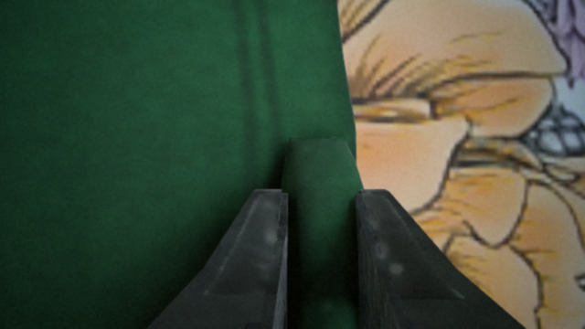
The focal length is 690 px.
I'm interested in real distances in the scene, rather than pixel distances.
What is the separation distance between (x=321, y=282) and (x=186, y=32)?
4.4cm

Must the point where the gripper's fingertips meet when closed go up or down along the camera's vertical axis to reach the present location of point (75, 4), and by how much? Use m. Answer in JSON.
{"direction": "up", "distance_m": 0.032}

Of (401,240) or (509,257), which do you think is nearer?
(401,240)

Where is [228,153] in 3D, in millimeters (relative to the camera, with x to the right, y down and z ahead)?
(-10, -2, 110)

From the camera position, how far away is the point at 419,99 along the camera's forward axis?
1.050 feet

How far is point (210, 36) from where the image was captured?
11.0 cm

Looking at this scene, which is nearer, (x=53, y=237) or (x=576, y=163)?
(x=53, y=237)

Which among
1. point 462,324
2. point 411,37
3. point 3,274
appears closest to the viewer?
point 462,324

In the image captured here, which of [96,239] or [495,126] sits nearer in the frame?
[96,239]

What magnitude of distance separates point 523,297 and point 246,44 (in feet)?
0.84

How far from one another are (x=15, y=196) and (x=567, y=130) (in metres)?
0.29

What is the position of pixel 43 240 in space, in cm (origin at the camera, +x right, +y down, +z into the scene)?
(-3.6, 1.1, 9.9)

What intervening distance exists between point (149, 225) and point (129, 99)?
0.02 m

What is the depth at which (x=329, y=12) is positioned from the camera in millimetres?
119

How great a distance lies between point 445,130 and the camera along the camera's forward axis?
322 mm

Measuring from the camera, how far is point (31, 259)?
0.10 meters

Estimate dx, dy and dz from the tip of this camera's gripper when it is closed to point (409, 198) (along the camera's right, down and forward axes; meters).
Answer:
(0.050, 0.007, 0.208)

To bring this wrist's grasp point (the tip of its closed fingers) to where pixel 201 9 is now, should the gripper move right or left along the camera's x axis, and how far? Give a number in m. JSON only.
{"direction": "left", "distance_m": 0.019}

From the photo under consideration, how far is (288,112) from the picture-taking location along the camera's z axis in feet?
0.37

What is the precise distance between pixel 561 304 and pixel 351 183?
0.27m

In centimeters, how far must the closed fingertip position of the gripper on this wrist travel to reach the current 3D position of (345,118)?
1.9

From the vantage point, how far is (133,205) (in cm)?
10.4

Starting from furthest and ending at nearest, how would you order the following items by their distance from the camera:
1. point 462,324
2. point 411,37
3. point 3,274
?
point 411,37 > point 3,274 > point 462,324

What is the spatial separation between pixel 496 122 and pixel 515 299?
8.4 centimetres

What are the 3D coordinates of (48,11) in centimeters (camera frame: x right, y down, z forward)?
(-3.5, -2.2, 10.0)

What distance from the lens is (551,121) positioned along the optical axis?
1.096ft

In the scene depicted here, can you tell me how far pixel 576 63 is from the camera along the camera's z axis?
0.34 meters
